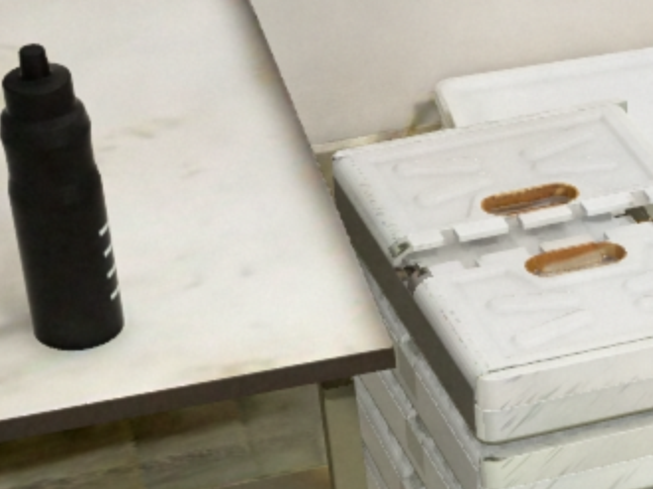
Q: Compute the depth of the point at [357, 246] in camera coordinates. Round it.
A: In camera coordinates, the point at [357, 246] has a depth of 3.4 metres.
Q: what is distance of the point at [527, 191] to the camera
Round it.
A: Relative to the camera, the point at [527, 191] sits at a depth of 3.4 metres.
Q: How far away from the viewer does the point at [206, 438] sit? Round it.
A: From where the picture was taken, the point at [206, 438] is about 2.7 metres away.
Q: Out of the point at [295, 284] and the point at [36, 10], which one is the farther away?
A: For the point at [295, 284] versus the point at [36, 10], the deeper object is the point at [36, 10].
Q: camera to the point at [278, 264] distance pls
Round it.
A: The point at [278, 264] appears at a camera distance of 2.6 metres.
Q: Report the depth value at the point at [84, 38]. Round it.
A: The camera is separated from the point at [84, 38] by 3.0 metres.
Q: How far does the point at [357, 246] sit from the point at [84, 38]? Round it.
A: The point at [84, 38] and the point at [357, 246] sit about 0.5 metres from each other.
